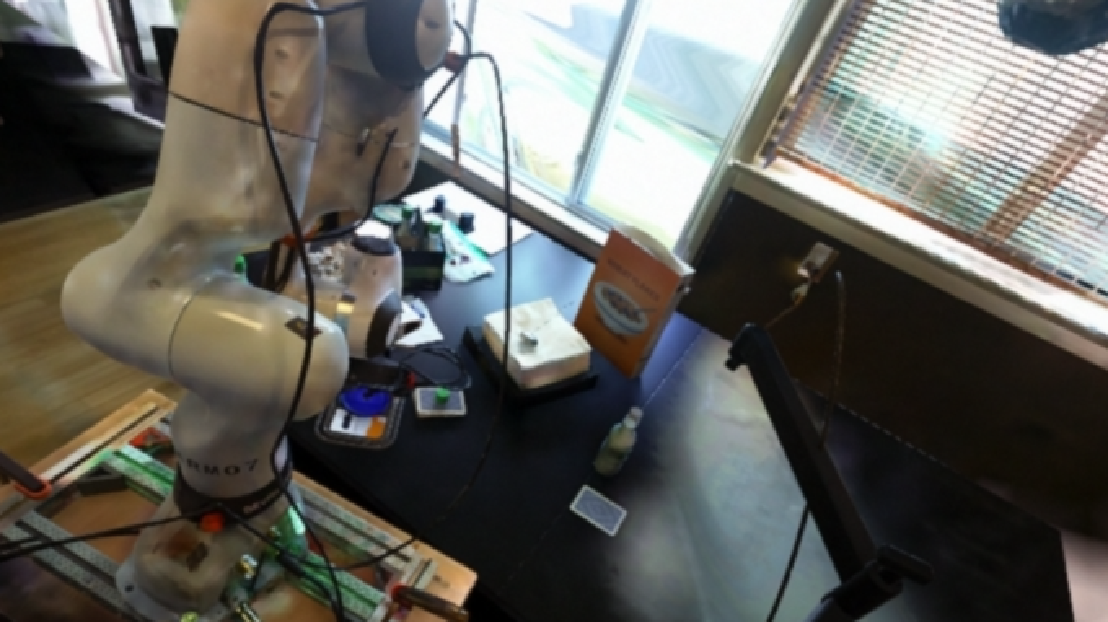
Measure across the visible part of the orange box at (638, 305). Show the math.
True span: about 20.2 cm
Opposite edges: (589, 280), (669, 322)
Span in pixels = sqrt((669 - 589)^2 + (322 - 280)^2) = 90 px
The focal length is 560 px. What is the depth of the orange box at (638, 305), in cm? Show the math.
Distance from the camera = focal length * true span / span in pixels = 560 * 20.2 / 90 = 125.7 cm
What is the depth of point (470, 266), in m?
1.419
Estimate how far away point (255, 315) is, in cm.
48.1
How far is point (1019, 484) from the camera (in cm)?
175.1
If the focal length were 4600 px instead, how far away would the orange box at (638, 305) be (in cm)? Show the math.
Distance from the camera = focal length * true span / span in pixels = 4600 * 20.2 / 90 = 1032.4 cm
